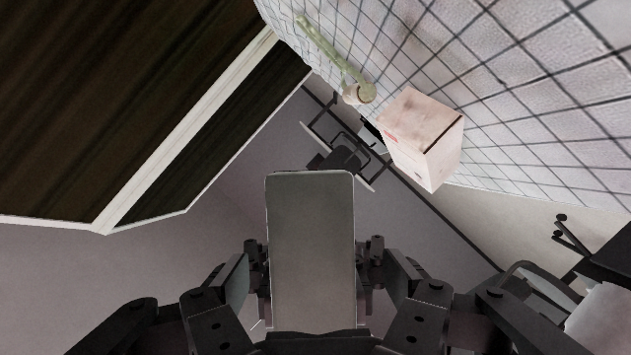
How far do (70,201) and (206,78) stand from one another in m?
0.651

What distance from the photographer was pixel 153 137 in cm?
97.1

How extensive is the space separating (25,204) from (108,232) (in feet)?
0.941

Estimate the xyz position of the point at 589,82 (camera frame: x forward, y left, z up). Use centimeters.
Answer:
(19.6, -20.6, 7.1)

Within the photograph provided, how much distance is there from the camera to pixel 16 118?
697 mm

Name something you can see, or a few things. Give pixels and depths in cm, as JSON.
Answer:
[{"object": "lint roller", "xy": [363, 95], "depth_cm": 51.1}, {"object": "whiteboard eraser", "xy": [314, 198], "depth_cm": 14.0}, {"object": "white lamp box", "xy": [426, 125], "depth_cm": 37.5}]

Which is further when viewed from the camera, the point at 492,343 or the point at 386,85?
the point at 386,85

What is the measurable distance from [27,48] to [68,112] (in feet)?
0.597

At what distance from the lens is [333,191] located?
0.140 m

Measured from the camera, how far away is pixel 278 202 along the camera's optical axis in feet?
0.460

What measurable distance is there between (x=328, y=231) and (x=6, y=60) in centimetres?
93.3

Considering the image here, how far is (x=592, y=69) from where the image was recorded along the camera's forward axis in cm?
18.7

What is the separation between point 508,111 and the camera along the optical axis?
0.290m

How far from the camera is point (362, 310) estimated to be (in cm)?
15.6

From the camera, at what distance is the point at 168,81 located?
878 millimetres

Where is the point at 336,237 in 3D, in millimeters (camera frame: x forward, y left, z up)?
(142, -12, -33)

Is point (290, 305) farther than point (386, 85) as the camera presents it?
No

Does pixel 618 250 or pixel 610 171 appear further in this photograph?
pixel 618 250
